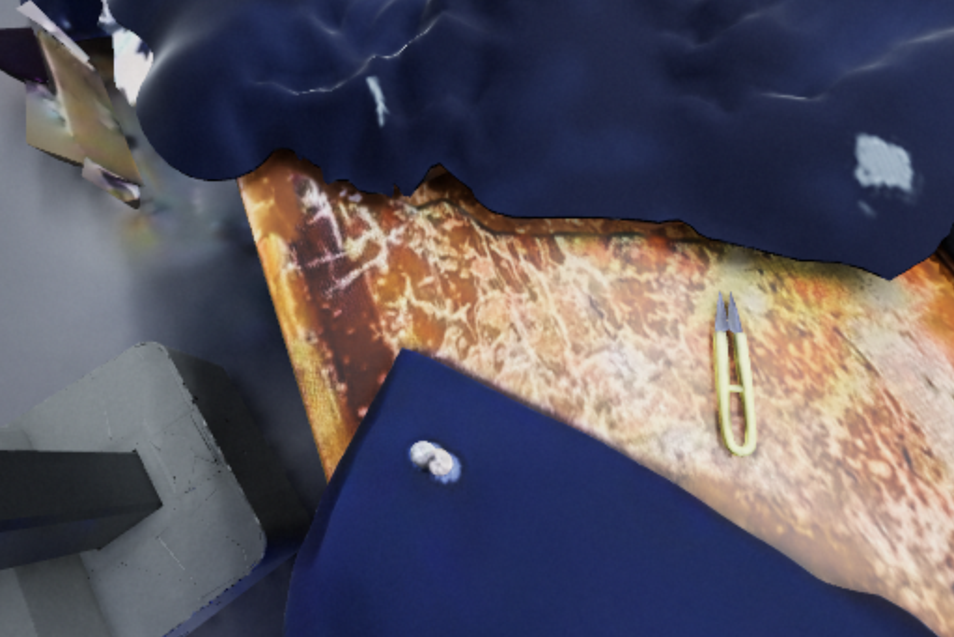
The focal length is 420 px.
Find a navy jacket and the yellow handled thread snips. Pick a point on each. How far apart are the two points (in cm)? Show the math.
Navy jacket: at (710, 79), depth ≈ 25.9 cm
Yellow handled thread snips: at (742, 350), depth ≈ 26.8 cm
Gap across the image ≈ 17.0 cm
Depth gap = 26.8 − 25.9 = 0.9 cm
Straight-line distance = √(gap across the image² + depth gap²) = √(17.0² + 0.9²) = 17.0 cm
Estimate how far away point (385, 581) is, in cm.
21.9
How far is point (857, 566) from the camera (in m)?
0.238
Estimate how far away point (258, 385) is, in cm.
104.0
